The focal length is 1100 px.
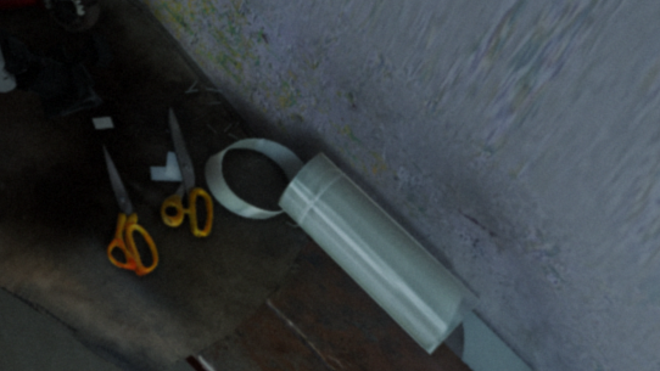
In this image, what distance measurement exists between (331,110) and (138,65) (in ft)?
1.20

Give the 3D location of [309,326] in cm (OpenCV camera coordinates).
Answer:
(-3.1, 21.7, 168.9)

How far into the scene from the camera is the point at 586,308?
159.0 cm

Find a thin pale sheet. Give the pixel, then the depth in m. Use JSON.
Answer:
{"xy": [487, 346], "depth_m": 1.736}

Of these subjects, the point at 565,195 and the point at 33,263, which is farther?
the point at 33,263

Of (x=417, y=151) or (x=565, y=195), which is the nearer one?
(x=565, y=195)

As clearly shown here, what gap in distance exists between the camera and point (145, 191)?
1.74 meters

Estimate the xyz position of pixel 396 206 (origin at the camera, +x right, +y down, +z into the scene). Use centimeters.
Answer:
(10.7, 3.3, 176.4)

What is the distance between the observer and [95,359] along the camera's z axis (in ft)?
6.75

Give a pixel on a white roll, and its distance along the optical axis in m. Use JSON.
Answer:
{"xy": [359, 239], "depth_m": 1.698}

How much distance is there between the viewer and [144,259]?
65.34 inches

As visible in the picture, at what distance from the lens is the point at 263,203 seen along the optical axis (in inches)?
70.93

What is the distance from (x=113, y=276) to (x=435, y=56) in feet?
1.87

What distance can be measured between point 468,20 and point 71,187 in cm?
65.8

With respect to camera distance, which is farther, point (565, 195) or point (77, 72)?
point (77, 72)

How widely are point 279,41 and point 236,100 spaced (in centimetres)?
18.1

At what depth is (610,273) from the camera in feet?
5.02

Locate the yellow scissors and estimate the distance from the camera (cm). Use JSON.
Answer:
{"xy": [133, 262], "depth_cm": 163.0}

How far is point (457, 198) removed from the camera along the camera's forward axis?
65.63 inches

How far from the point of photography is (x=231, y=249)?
172.5 cm
